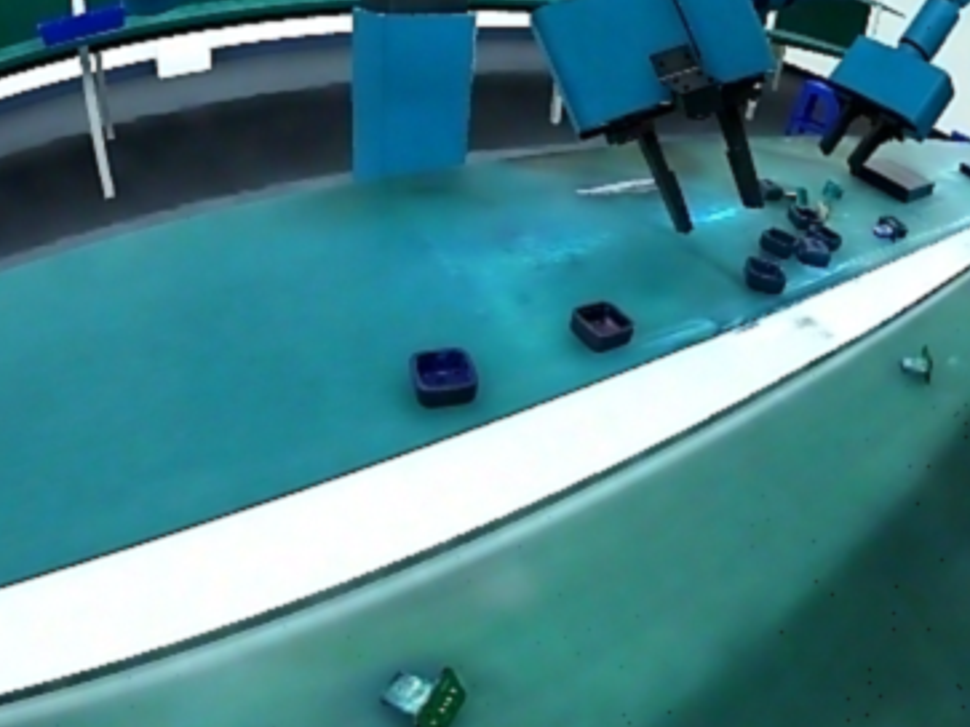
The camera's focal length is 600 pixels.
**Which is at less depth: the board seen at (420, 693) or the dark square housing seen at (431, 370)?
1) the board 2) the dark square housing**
1

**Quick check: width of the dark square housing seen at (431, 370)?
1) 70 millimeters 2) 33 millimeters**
2

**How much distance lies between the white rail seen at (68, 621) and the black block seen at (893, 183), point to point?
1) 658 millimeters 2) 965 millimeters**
2

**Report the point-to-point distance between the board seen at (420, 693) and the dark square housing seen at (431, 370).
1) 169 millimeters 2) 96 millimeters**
1

